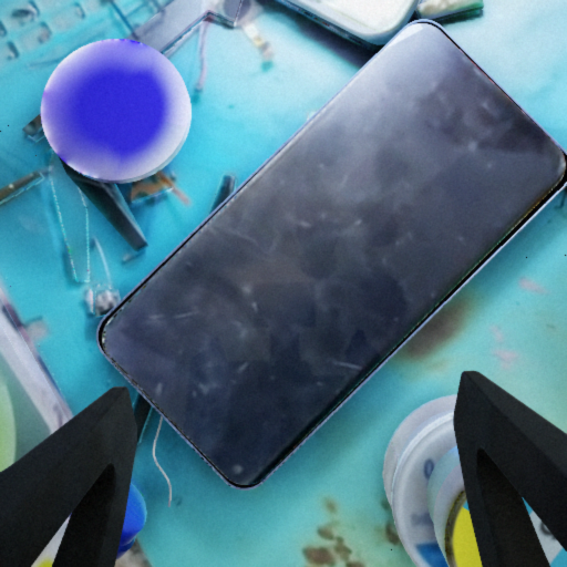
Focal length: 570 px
- viewer distance to the thin brown strip seen at (x=4, y=194): 0.207m.
- camera range to the dark rectangular slab seen at (x=463, y=284): 0.192m.
- range to the surface at (x=160, y=503): 0.202m.
- distance from camera to the blue round cap seen at (x=114, y=92): 0.191m.
- the dark rectangular slab seen at (x=463, y=284) → the surface at (x=160, y=503) length: 0.130m.
- the surface at (x=134, y=320) depth (from camera): 0.192m.
- 3D dist the thin brown strip seen at (x=4, y=194) to the blue round cap seen at (x=114, y=92): 0.057m.
